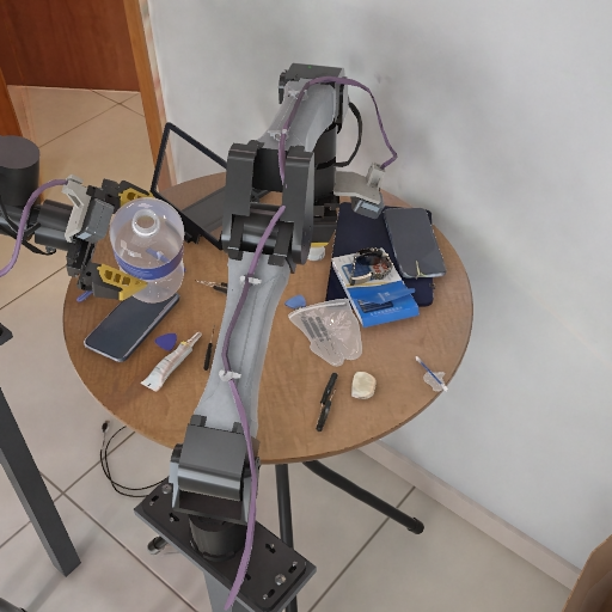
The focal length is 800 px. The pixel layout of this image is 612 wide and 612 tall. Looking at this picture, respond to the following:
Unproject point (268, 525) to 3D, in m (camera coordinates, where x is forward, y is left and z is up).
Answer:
(1.771, 0.084, -0.487)

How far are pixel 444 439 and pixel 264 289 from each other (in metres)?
0.93

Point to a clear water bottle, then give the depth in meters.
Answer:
(146, 243), 0.917 meters

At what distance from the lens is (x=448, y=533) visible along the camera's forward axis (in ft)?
5.74

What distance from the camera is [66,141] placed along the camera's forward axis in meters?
2.85

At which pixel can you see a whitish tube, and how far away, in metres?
[182, 352], 1.083 metres

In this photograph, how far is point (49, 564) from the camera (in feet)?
5.62

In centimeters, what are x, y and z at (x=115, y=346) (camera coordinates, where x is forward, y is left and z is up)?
(110.2, 26.3, -5.5)

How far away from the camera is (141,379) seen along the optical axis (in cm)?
107.0

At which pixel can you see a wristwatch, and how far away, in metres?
(374, 259), 1.162 metres

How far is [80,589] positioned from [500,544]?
0.90 metres

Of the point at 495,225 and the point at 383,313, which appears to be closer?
the point at 383,313

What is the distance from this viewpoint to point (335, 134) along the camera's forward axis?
3.527 ft

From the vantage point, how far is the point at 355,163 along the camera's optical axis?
1369 millimetres

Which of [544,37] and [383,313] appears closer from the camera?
[544,37]

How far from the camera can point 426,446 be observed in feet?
5.68

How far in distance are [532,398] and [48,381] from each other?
1.25 meters

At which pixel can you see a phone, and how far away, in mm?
[135,325], 1129 mm

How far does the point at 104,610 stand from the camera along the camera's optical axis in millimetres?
1641

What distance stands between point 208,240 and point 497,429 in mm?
686

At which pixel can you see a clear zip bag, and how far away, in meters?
(328,328), 1.109 meters
